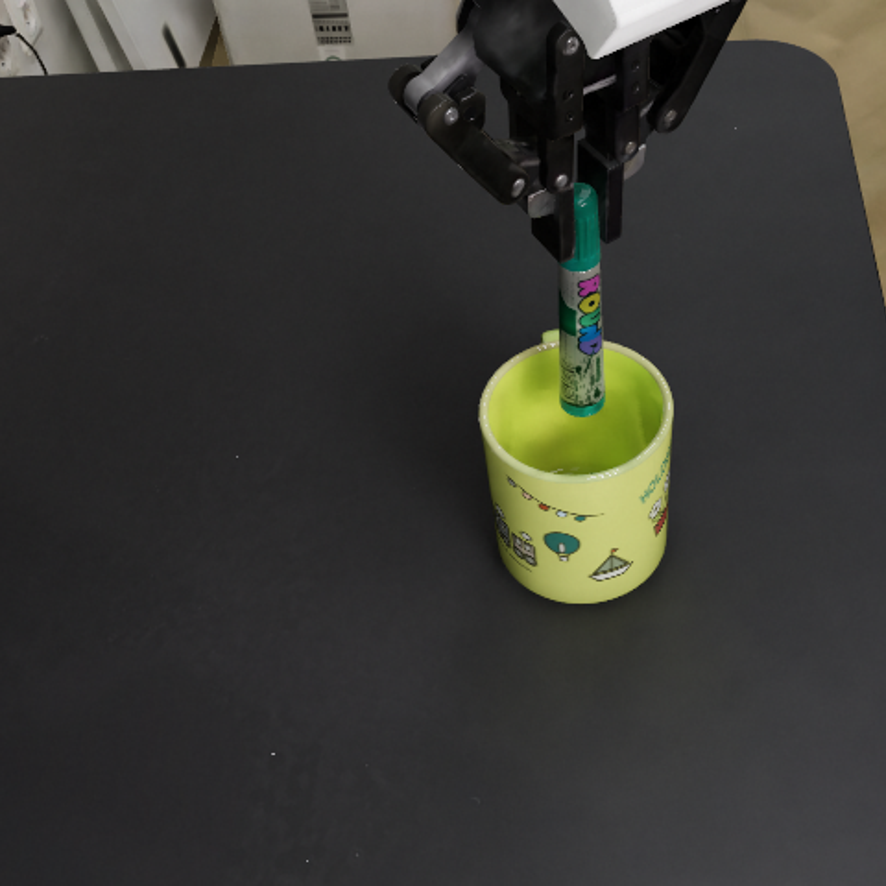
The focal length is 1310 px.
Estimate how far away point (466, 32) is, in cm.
42.3
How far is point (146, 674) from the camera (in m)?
0.63
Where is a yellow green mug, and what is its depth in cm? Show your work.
Location: (589, 545)
Edges: (485, 462), (669, 471)
Size in pixels = √((669 − 485)² + (471 − 462)²) = 184 px
Real size ≈ 8.2 cm
Depth = focal length × real size / size in pixels = 1310 × 8.2 / 184 = 58.4 cm
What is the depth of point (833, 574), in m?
0.62
